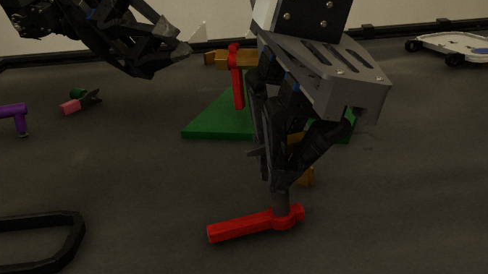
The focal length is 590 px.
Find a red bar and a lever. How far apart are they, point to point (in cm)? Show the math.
Red bar: pixel (278, 216), depth ≈ 41.5 cm
Lever: pixel (239, 76), depth ≈ 60.1 cm
Gap across the image ≈ 11.7 cm
Depth gap = 60.1 - 41.5 = 18.6 cm
Distance = √(gap across the image² + depth gap²) = √(11.7² + 18.6²) = 22.0 cm
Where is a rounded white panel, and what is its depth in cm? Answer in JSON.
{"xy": [465, 47], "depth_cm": 82.4}
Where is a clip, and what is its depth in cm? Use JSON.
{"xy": [70, 108], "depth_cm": 68.8}
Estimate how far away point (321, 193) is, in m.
0.471
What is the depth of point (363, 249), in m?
0.393
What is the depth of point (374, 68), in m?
0.336
